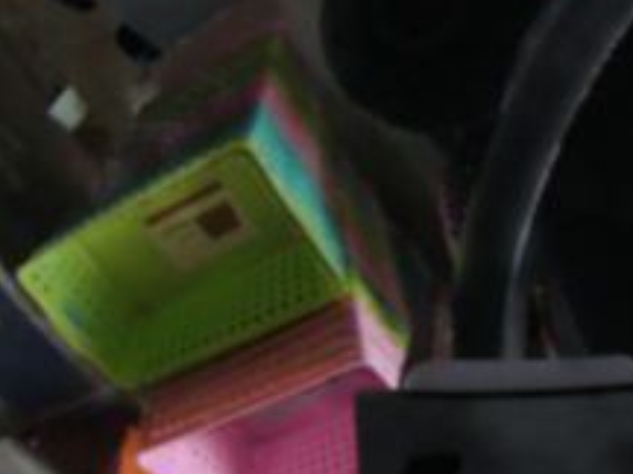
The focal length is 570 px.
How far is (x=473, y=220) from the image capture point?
119 millimetres

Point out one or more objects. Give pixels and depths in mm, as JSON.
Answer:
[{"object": "green basket", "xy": [197, 235], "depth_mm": 558}, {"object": "black plastic pot", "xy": [438, 59], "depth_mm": 841}]

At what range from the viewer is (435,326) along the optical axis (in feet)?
0.384

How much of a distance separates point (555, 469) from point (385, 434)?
1.2cm

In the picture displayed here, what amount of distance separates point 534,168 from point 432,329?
0.040 m

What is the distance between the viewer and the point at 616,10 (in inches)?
3.46

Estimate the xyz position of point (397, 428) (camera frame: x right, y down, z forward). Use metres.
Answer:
(0.005, 0.013, 0.038)

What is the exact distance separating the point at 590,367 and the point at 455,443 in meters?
0.018

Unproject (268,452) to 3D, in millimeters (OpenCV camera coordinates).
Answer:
(-65, 246, 622)

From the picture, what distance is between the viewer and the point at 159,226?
553 mm

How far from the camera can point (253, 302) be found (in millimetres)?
531

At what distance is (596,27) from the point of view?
90mm

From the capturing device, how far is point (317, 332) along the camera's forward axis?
1.599 ft

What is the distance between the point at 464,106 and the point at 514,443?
758mm

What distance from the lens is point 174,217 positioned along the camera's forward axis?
0.547 meters
